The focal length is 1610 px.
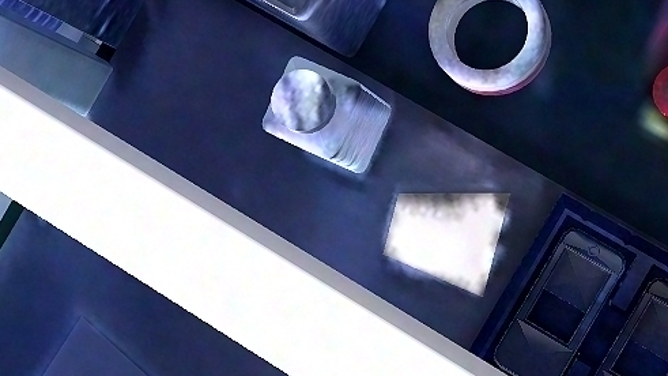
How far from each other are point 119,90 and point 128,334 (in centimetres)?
18.0

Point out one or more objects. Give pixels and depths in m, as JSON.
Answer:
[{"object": "translucent bottle", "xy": [325, 126], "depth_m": 1.041}]

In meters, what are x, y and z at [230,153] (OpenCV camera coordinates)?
(-0.075, -0.025, 1.163)

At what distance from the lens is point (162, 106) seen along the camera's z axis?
1.18 meters

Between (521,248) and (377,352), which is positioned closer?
(377,352)

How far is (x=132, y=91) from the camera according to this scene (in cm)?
118.6

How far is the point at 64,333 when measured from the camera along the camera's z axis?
1180 millimetres

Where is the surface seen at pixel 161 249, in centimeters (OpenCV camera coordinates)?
(-7.3, 2.6, 67.6)

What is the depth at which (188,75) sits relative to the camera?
117.7 centimetres

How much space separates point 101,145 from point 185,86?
488mm

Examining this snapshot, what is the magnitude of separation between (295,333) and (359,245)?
476mm

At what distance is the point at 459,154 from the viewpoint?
1122mm

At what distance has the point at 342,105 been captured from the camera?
104.0cm

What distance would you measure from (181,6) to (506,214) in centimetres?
28.7

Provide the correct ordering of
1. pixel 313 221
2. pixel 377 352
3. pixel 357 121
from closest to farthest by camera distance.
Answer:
pixel 377 352 < pixel 357 121 < pixel 313 221

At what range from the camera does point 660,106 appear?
1.09 meters

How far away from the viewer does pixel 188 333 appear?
1157 millimetres

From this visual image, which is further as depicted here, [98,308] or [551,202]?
[98,308]
